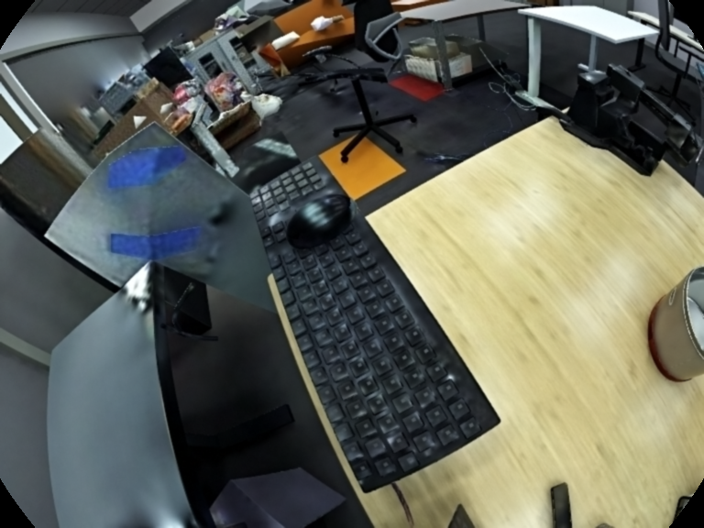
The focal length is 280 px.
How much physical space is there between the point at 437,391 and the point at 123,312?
2.601 feet

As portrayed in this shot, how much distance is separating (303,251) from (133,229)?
0.365 meters

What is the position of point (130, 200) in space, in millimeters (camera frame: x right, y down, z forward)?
(-384, -111, 380)

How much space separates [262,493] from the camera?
1.885 ft

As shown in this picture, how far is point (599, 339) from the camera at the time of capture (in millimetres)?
230

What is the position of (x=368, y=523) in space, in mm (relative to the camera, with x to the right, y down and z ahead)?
(61, 931, 715)

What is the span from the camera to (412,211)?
405mm

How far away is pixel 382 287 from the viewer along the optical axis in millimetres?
277

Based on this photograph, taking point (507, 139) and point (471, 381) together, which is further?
point (507, 139)

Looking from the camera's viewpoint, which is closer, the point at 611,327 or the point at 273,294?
the point at 611,327

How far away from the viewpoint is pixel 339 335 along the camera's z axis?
264mm

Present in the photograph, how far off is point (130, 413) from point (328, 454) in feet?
2.420

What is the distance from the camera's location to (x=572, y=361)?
9.15 inches

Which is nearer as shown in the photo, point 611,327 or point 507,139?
point 611,327

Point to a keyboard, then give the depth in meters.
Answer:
(355, 299), 0.280 meters

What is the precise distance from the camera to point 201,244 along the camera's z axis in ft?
1.703

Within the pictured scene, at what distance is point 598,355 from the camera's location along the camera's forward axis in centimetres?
22.2

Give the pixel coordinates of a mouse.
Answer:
[303,224]

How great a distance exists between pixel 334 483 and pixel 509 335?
3.137ft
